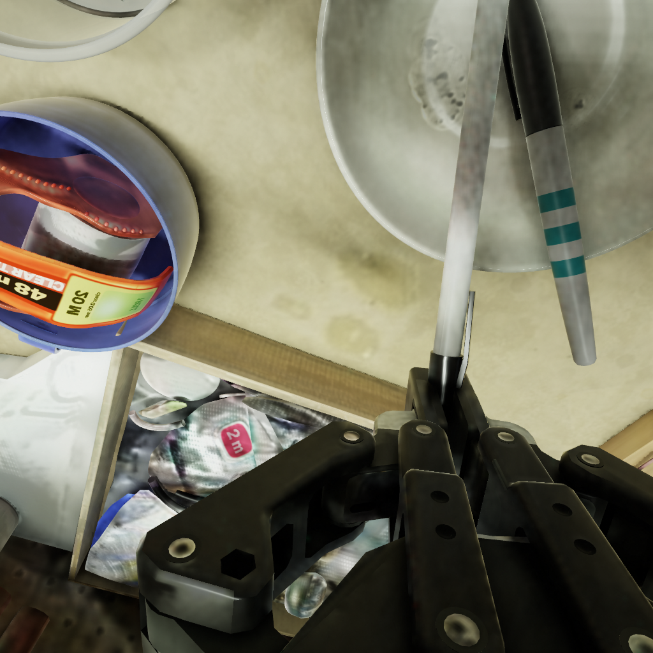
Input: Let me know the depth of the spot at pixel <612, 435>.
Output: roughly 30.8 centimetres
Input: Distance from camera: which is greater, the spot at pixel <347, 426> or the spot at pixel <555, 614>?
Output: the spot at pixel <347, 426>
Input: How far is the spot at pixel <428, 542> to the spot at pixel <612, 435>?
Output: roughly 28.1 centimetres
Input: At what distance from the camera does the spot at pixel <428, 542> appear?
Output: roughly 8.1 centimetres
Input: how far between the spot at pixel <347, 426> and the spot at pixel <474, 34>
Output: roughly 11.2 centimetres
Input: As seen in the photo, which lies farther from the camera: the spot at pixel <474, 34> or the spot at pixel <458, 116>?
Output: the spot at pixel <458, 116>
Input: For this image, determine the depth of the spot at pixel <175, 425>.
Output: roughly 27.8 centimetres
